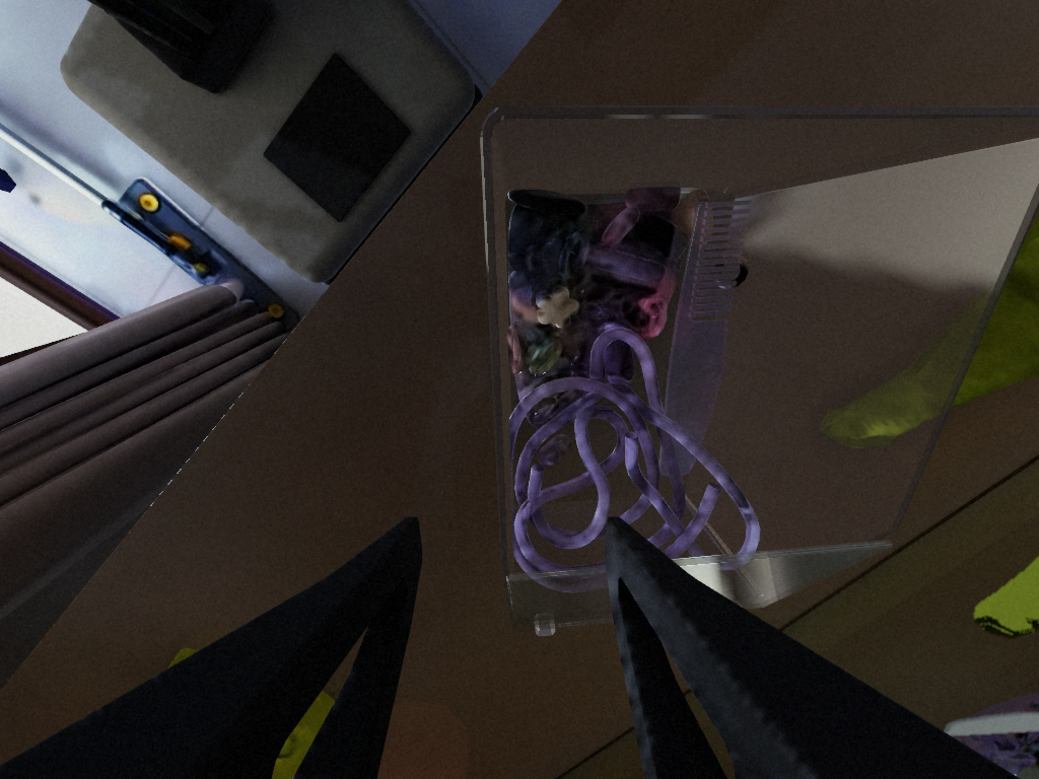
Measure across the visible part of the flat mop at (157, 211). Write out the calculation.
Actual size ≈ 9.8 cm
Opposite edges: (139, 236), (168, 197)
Size in the image = √((168 - 139)² + (236 - 197)²) = 49 px
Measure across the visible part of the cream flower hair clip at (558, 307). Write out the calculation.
Actual size ≈ 1.7 cm
Opposite edges: (539, 307), (579, 307)
Size in the image = 579 - 539 = 40 px
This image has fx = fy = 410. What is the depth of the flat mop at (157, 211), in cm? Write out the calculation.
Distance = focal length · actual size / size in the image = 410 · 9.8 / 49 = 82.0 cm
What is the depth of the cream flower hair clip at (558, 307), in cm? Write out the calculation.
Distance = focal length · actual size / size in the image = 410 · 1.7 / 40 = 17.4 cm
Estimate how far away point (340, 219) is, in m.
0.724
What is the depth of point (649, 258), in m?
0.186
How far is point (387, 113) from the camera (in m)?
0.670
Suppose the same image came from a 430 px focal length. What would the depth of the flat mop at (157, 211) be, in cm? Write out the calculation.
Distance = focal length · actual size / size in the image = 430 · 9.8 / 49 = 86.0 cm
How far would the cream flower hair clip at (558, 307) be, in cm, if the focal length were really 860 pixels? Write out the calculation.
Distance = focal length · actual size / size in the image = 860 · 1.7 / 40 = 36.5 cm
